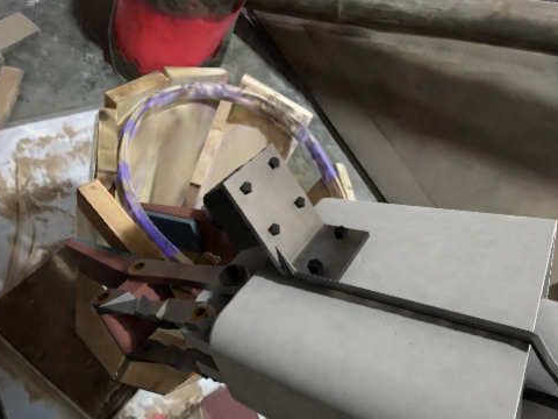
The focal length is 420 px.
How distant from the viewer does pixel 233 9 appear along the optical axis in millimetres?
577

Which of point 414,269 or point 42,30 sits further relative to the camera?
point 42,30

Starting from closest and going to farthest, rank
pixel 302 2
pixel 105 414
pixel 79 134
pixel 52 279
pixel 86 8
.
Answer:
pixel 105 414 < pixel 52 279 < pixel 79 134 < pixel 302 2 < pixel 86 8

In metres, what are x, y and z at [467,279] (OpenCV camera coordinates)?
(0.052, 0.019, 0.117)

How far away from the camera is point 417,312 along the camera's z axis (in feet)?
0.356

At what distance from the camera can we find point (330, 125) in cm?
81.0

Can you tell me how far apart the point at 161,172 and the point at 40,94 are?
396 millimetres

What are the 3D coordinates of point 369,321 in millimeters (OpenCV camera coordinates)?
(24, 30, 113)

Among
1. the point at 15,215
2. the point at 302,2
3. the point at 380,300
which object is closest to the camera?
the point at 380,300

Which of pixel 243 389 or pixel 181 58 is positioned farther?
pixel 181 58

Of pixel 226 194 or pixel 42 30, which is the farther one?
pixel 42 30

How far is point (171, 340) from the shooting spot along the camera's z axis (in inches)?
10.08

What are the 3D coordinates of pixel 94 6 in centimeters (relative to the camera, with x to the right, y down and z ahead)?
(-32.8, -36.0, 73.7)

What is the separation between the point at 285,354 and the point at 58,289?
390 mm

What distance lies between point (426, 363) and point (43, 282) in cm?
42.7

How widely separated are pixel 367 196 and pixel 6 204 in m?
0.559

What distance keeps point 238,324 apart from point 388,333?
1.69 inches

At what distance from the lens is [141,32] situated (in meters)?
0.598

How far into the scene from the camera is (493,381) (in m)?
0.091

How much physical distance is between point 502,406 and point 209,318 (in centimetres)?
8.5

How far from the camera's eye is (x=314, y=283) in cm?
12.5

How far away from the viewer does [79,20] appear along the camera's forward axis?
0.711m

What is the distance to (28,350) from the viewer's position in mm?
392
